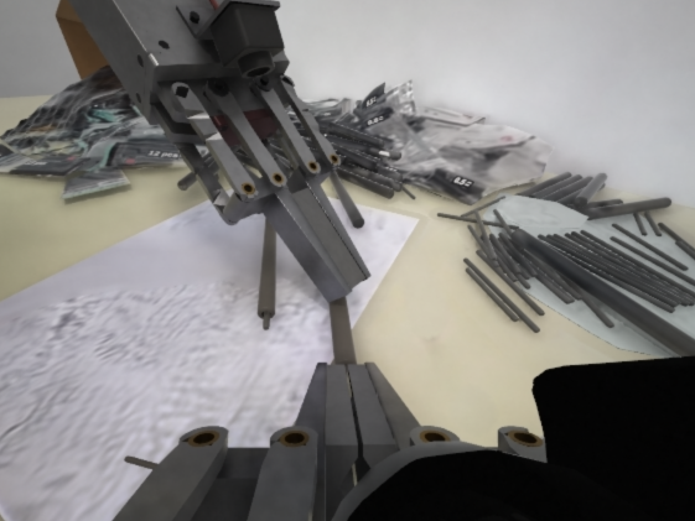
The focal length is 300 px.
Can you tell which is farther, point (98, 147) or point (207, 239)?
point (98, 147)

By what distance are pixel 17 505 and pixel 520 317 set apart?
0.240 meters

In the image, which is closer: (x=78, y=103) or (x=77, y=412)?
(x=77, y=412)

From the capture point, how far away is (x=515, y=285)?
0.209m

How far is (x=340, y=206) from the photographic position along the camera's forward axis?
1.008 ft

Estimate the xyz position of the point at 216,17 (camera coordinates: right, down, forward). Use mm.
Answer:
(-58, -106, 129)

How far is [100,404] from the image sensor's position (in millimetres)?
127

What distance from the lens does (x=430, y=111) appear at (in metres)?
0.471

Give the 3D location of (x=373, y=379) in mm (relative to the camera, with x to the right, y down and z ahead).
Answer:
(9, 43, 111)

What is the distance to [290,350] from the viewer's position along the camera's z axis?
157mm

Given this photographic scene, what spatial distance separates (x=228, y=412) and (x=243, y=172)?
0.109 meters

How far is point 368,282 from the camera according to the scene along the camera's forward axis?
207mm

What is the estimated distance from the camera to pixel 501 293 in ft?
0.662

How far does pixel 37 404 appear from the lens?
125mm

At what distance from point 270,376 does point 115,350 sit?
0.084 meters

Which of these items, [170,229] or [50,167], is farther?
[50,167]

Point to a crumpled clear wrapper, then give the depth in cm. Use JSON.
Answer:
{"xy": [423, 166], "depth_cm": 37.6}

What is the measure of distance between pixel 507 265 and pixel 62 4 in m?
1.178
